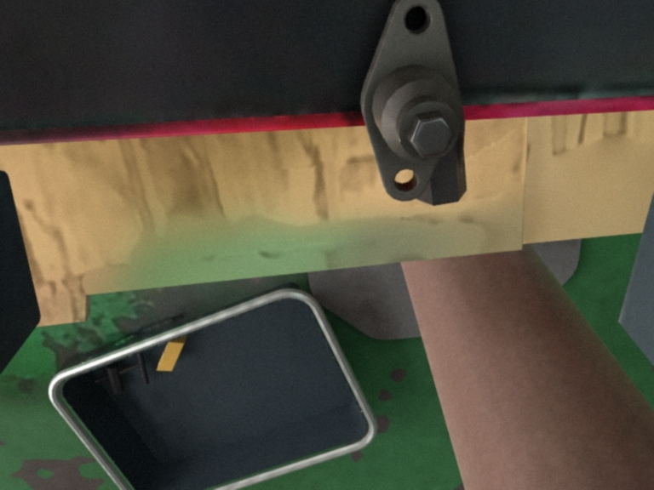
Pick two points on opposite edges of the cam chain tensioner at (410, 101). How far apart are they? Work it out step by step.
Real size ≈ 3.8 cm
Edges: (391, 8), (428, 182)
Apparent size = √((428 - 391)² + (182 - 8)²) = 178 px
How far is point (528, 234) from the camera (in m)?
0.320
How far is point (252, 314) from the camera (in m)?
1.102
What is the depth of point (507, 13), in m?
0.126
